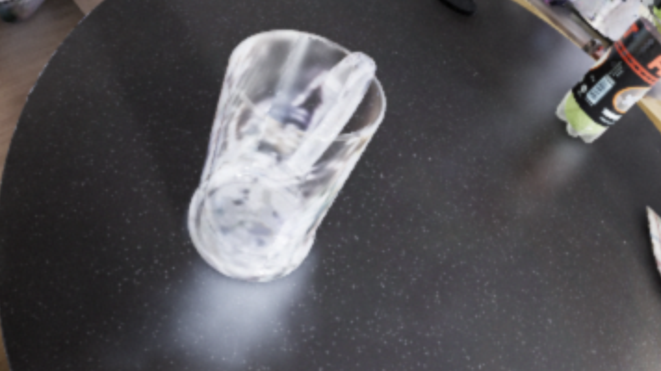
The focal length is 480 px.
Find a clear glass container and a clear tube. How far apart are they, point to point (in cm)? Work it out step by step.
Clear glass container: pixel (290, 91), depth ≈ 29.3 cm
Clear tube: pixel (630, 76), depth ≈ 48.8 cm
Gap in the image plane ≈ 42.0 cm
Depth gap = 48.8 - 29.3 = 19.5 cm
Straight-line distance = sqrt(gap in the image plane^2 + depth gap^2) = sqrt(42.0^2 + 19.5^2) = 46.3 cm
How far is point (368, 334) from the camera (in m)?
0.349
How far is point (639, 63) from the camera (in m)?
0.470
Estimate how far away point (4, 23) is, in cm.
130.8
